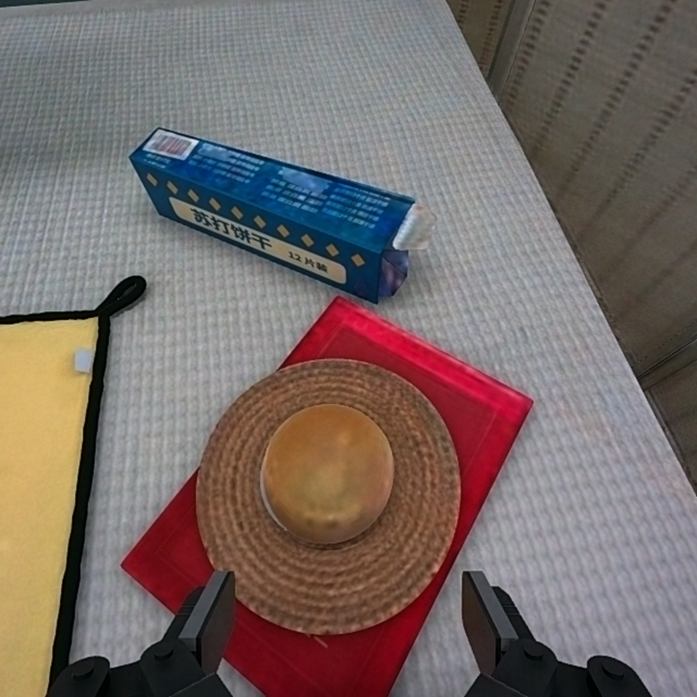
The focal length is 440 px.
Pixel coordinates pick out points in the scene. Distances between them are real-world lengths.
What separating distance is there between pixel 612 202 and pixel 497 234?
0.394m

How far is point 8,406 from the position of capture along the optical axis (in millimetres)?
292

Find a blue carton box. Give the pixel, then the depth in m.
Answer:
(318, 241), 0.303 m

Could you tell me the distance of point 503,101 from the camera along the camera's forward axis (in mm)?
637

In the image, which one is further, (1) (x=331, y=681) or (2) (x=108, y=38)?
(2) (x=108, y=38)

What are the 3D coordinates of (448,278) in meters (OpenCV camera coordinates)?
(0.079, -0.055, 0.344)

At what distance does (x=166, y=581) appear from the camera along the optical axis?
239 mm

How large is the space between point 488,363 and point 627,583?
5.83 inches

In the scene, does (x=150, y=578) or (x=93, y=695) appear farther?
(x=150, y=578)

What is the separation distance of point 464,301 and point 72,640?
32.1cm

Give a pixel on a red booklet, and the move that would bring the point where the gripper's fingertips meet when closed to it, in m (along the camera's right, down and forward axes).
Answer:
(268, 659), offset (-0.041, 0.066, 0.051)

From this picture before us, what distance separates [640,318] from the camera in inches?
29.06

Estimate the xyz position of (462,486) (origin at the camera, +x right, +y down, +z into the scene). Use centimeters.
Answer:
(6.8, 8.2, 26.0)

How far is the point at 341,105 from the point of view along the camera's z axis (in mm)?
451

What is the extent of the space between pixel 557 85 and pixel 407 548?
2.032 feet

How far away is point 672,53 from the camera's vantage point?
0.483m

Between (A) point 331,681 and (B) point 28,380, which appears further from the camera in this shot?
(B) point 28,380

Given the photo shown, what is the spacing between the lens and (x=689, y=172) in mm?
549

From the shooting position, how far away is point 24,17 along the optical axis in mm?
545
